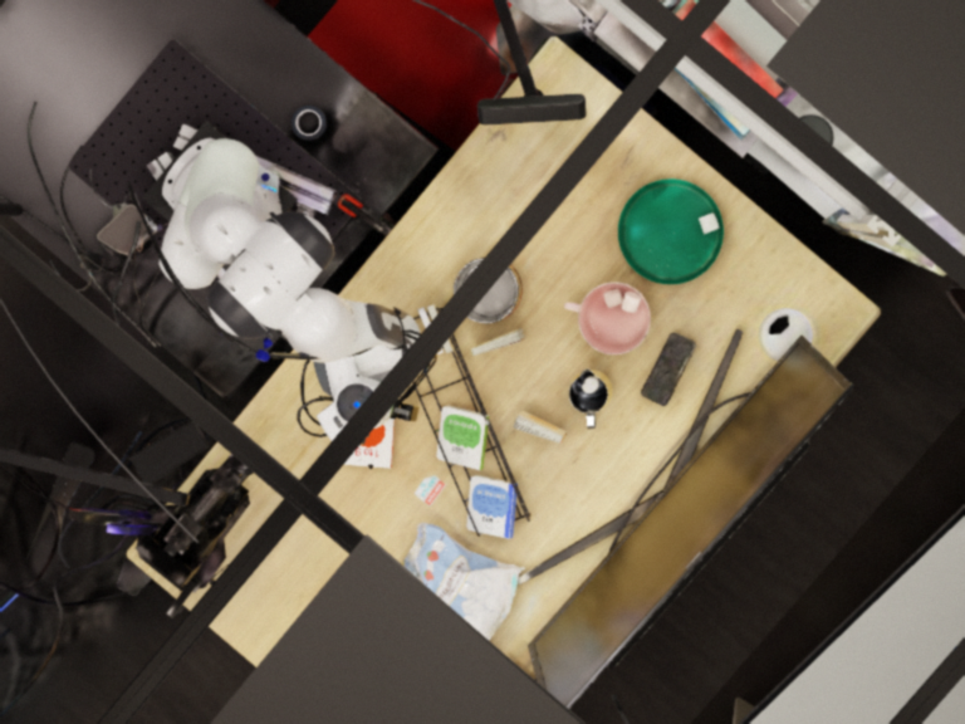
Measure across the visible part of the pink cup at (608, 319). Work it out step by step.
Actual span ≈ 13.0 cm
Edge pixels: (583, 336), (644, 296)
Apparent span = √((644 − 583)² + (336 − 296)²) = 73 px
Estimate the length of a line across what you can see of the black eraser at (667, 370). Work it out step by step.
Actual span ≈ 12.8 cm
Edge pixels: (652, 402), (684, 337)
Apparent span = √((684 − 652)² + (402 − 337)²) = 72 px
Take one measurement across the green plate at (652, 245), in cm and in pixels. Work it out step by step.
Actual span ≈ 18.5 cm
Edge pixels: (670, 178), (670, 283)
Apparent span = 283 − 178 = 105 px
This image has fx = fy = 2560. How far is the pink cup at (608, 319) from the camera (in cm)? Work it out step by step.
Distance = focal length × actual span / apparent span = 2560 × 13.0 / 73 = 455.9 cm
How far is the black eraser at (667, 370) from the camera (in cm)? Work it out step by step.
Distance = focal length × actual span / apparent span = 2560 × 12.8 / 72 = 455.1 cm
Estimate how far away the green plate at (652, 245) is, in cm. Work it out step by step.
Distance = focal length × actual span / apparent span = 2560 × 18.5 / 105 = 451.0 cm
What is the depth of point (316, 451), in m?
4.611
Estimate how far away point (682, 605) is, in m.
5.318
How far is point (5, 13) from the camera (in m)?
4.663
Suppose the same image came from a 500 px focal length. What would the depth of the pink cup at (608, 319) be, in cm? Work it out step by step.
Distance = focal length × actual span / apparent span = 500 × 13.0 / 73 = 89.0 cm
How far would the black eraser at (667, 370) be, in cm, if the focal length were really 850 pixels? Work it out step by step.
Distance = focal length × actual span / apparent span = 850 × 12.8 / 72 = 151.1 cm
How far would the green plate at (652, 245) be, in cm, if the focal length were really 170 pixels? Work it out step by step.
Distance = focal length × actual span / apparent span = 170 × 18.5 / 105 = 30.0 cm
